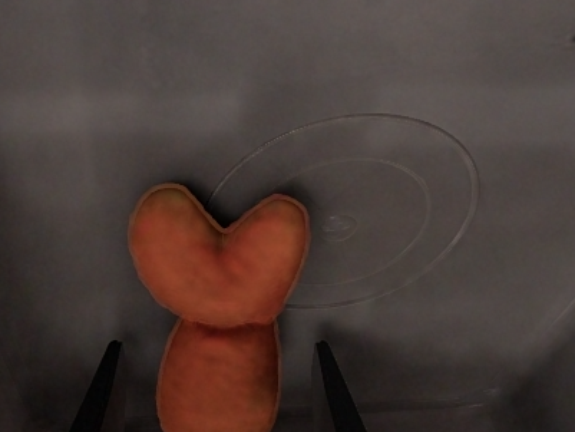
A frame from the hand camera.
[request] How far is the surface at [330, 319] in front of your fingers, counting only the gripper's forward direction in cm? Round it. Answer in JSON.
[reply] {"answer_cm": 1}
[request] Find the gripper-frame vertical offset from the pointing axis to the surface at [518, 414]. Report lengths in cm. Round it. Answer in JSON. Count down as positive.
[reply] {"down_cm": 4}
[request] How far must the end effector travel sideways and vertically to aim directly at the surface at [539, 376] in cm? Round it. Answer in JSON. Use signs: + is left and down.
[reply] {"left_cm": -9, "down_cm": 2}
[request] Is the gripper lined up with the surface at [330, 319] to within 1cm? Answer in JSON.
[reply] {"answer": false}
